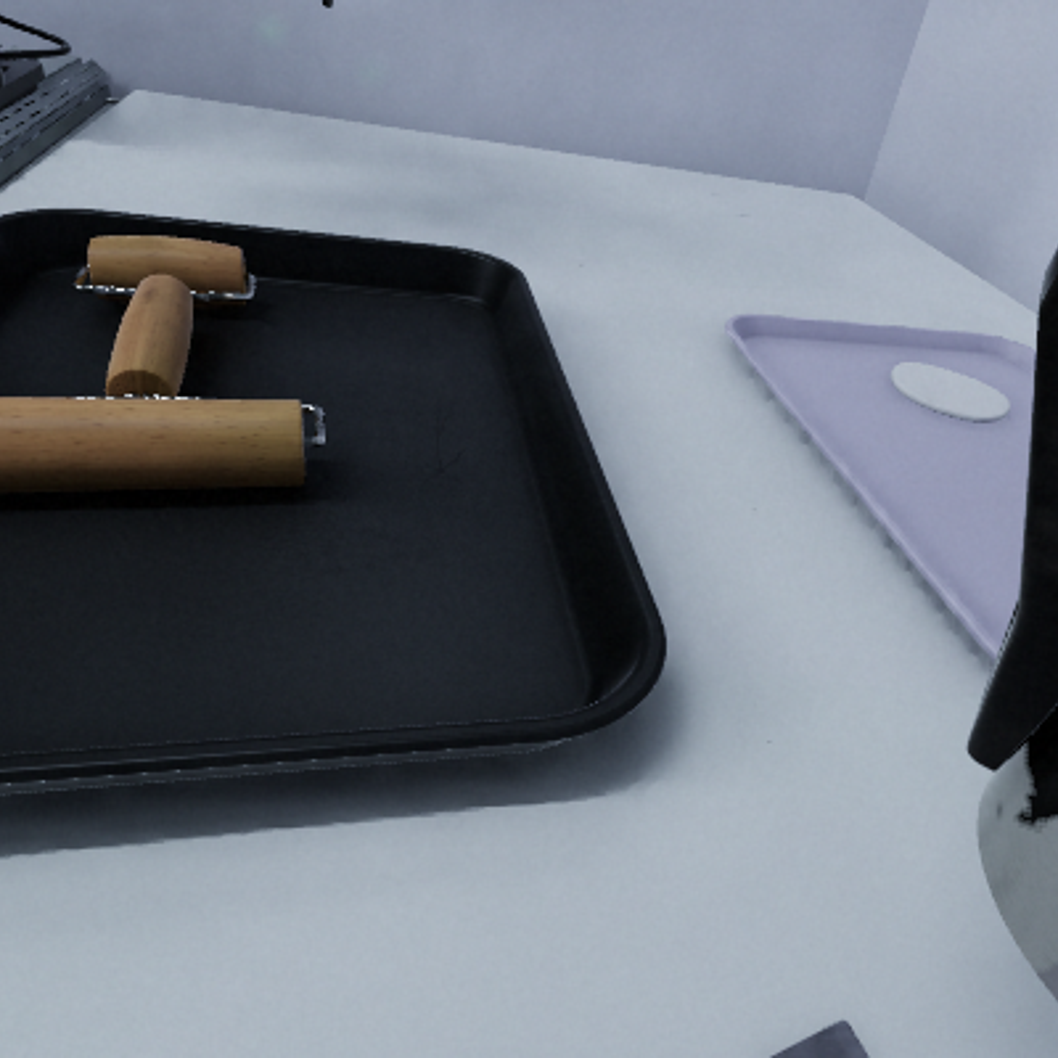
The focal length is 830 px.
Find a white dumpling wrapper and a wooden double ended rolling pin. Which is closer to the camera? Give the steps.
White dumpling wrapper: at (942, 392), depth ~ 46.2 cm
Wooden double ended rolling pin: at (149, 376), depth ~ 28.8 cm
Depths: 28.8 < 46.2
Answer: wooden double ended rolling pin
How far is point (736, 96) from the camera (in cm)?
84.9
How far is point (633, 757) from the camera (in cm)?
22.1
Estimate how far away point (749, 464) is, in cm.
36.7
